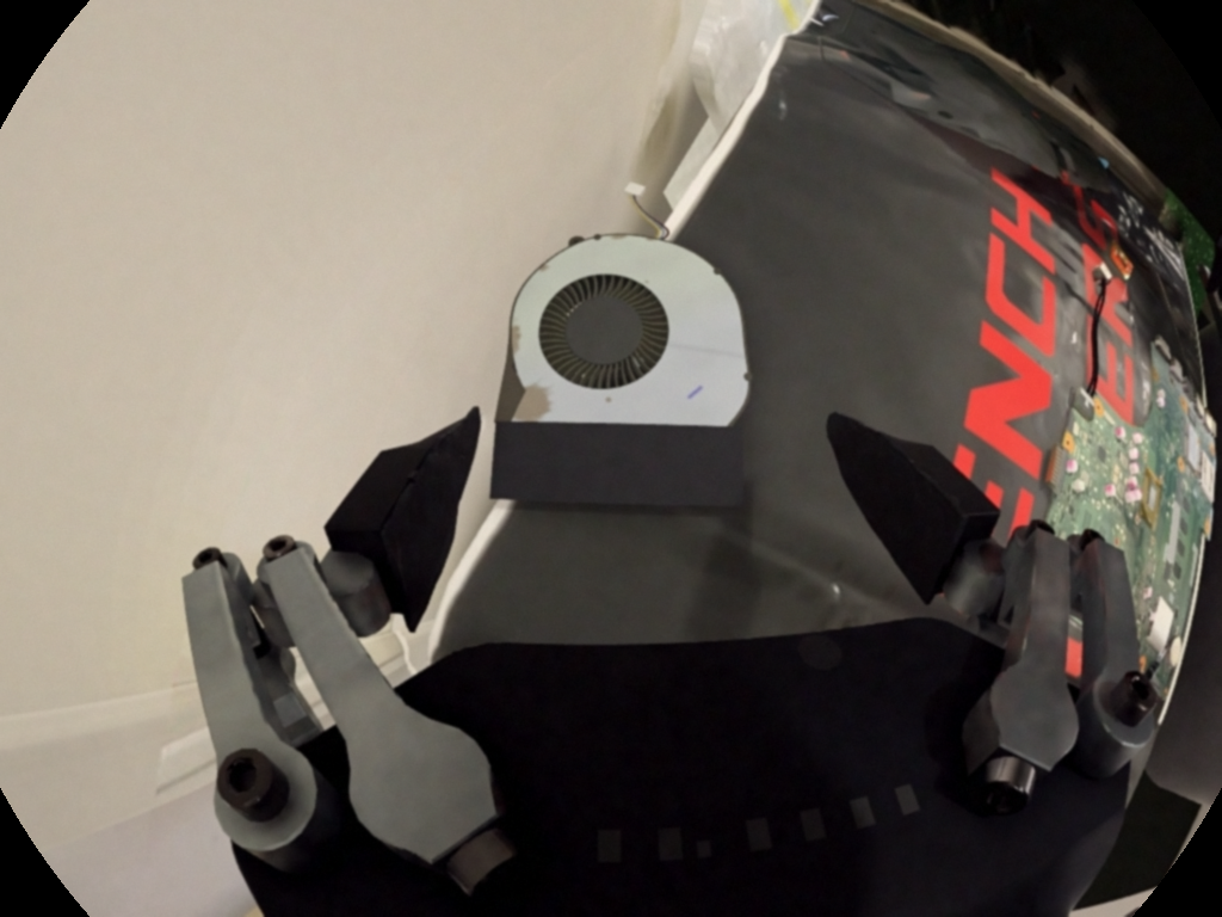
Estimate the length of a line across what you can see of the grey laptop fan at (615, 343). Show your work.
True span ~ 8.2 cm
Endpoints: (508, 337), (746, 352)
Span in pixels = sqrt((746 - 508)**2 + (352 - 337)**2) = 238 px
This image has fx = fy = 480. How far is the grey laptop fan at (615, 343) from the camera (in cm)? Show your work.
Depth = focal length * true span / span in pixels = 480 * 8.2 / 238 = 16.5 cm
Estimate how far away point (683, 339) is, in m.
0.157
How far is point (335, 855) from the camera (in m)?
0.024
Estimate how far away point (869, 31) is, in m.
0.214
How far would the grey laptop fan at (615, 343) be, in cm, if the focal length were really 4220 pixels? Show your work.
Depth = focal length * true span / span in pixels = 4220 * 8.2 / 238 = 145.4 cm
